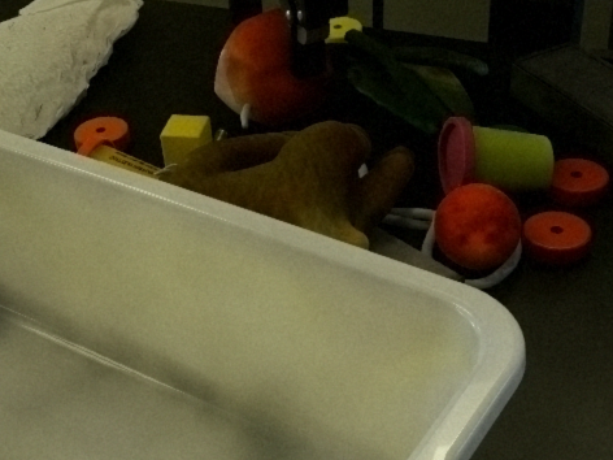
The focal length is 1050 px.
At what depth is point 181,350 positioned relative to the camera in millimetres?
494

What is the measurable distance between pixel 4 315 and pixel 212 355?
0.453 feet

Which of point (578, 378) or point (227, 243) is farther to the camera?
point (578, 378)

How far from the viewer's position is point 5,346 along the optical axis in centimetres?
53.5

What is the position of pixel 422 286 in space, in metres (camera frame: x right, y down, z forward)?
(0.044, 0.021, 0.399)

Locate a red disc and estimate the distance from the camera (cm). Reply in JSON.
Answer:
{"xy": [547, 239], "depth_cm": 56.9}

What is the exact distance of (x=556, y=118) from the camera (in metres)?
0.677

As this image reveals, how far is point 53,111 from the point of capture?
719mm

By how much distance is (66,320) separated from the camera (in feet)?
1.756

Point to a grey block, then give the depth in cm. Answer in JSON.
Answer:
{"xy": [599, 103], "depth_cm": 65.2}

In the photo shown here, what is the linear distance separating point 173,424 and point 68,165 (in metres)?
0.130

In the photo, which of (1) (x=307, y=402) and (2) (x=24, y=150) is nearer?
(1) (x=307, y=402)

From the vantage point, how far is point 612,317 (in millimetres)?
533

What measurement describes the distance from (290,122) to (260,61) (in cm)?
6.5

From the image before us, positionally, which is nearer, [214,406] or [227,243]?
[227,243]

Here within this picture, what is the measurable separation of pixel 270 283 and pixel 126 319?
0.329ft

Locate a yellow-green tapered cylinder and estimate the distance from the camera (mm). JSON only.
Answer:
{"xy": [516, 153], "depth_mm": 599}

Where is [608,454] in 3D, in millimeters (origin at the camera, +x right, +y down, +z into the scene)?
(132, 98, 461)

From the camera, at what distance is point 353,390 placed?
44.1cm

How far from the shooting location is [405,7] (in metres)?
2.560
